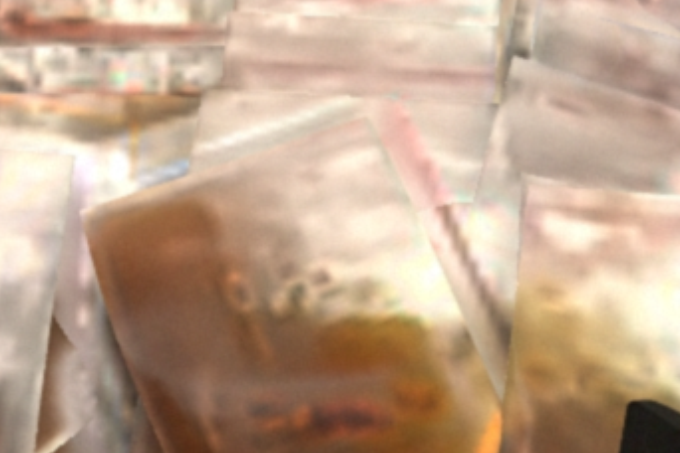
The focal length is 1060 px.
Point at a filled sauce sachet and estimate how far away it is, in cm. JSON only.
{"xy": [299, 418], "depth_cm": 23.7}
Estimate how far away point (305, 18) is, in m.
0.282
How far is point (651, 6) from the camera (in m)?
0.278
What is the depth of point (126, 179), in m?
0.272
